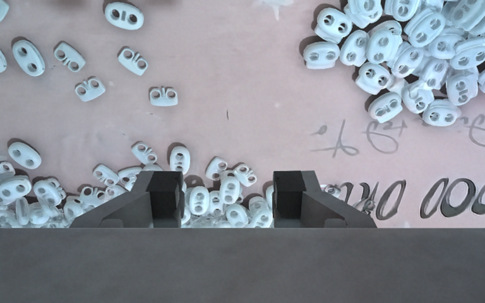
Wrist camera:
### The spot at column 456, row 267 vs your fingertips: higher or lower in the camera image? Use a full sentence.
In the camera image, the spot at column 456, row 267 appears lower than the fingertips.

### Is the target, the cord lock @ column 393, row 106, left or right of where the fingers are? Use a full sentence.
In this image, the cord lock @ column 393, row 106 sits on the gripper's right.

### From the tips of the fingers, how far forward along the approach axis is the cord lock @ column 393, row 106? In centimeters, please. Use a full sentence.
The remaining forward travel before the fingers are even with the cord lock @ column 393, row 106 is 12.2cm.

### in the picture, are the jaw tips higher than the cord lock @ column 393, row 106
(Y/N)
N.

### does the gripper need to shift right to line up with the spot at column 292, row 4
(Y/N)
Y

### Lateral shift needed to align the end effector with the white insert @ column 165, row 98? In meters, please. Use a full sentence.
The side-to-side move that centers the gripper on the white insert @ column 165, row 98 is 0.045m left.

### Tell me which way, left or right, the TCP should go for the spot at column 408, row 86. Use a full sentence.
With respect to the fingers, the spot at column 408, row 86 is located on the right.

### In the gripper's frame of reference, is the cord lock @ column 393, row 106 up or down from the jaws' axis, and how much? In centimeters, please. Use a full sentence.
The up/down offset of the cord lock @ column 393, row 106 from the tool axis, in the gripper's own frame, is 1.1cm down.

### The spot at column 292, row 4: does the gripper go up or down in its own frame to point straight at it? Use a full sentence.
To aim directly at the spot at column 292, row 4, the end effector must shift, in its own frame, up.

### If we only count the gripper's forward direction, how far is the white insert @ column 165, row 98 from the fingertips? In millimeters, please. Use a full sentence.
For the fingertips to be even with the white insert @ column 165, row 98, the arm must advance 122mm.

